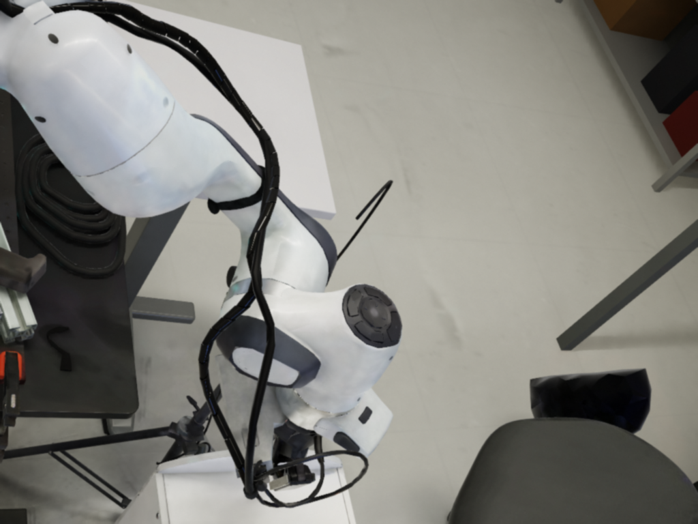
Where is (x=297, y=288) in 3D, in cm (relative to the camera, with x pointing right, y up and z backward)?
(-5.1, -2.7, -99.0)

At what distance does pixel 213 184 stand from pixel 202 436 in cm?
82.9

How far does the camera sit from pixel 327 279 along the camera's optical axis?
1.056m

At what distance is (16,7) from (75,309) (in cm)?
69.2

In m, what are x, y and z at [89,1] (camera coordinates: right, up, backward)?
(-0.219, 0.220, -0.840)

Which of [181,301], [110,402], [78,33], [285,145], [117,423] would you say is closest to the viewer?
[78,33]

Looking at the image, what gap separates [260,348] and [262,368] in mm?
50

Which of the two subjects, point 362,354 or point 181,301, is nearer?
point 362,354

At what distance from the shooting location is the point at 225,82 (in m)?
1.004

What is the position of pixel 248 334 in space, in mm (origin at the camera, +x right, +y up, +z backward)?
(-97, -70, -957)

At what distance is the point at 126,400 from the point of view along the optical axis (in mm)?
1370

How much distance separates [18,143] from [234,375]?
67.8cm

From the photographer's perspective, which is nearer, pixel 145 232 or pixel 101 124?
pixel 101 124

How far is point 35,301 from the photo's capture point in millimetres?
1393

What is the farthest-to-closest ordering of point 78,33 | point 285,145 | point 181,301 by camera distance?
1. point 181,301
2. point 285,145
3. point 78,33

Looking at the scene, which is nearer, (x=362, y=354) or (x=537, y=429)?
(x=362, y=354)

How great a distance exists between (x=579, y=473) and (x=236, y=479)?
96.5 centimetres

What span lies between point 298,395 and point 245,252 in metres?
0.159

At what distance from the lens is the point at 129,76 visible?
79.4 cm

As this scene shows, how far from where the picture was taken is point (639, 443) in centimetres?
210.7

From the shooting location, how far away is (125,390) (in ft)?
4.523

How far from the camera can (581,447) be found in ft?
6.623

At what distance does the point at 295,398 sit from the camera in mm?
1043
